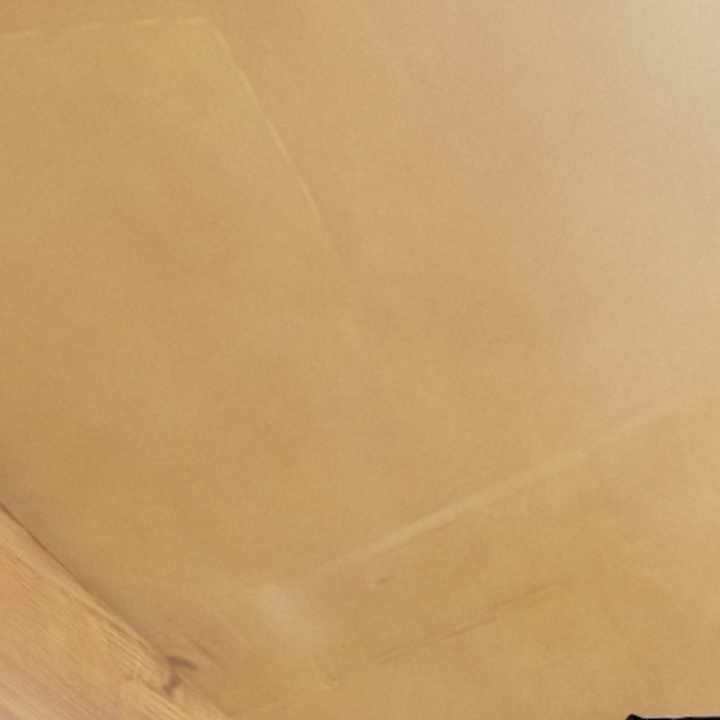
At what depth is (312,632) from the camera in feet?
2.15

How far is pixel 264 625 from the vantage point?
0.65 meters

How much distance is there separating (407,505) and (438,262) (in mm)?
198

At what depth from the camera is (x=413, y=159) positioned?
47.3 cm

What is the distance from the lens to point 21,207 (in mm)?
472

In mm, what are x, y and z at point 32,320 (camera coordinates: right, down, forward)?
(-230, -34, 511)

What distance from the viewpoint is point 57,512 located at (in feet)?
1.93

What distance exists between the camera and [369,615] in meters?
0.65

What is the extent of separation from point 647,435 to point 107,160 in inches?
17.02

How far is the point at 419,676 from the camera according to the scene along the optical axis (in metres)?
0.69

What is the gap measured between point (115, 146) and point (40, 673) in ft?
1.29

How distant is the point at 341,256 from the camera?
500 millimetres

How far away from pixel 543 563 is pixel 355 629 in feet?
0.58

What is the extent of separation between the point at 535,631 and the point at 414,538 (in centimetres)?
16.9

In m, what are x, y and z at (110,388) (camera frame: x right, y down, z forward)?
(-0.181, 0.018, 0.538)

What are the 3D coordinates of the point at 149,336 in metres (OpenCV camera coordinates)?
(-0.145, -0.018, 0.521)

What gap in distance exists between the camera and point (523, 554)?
618 mm
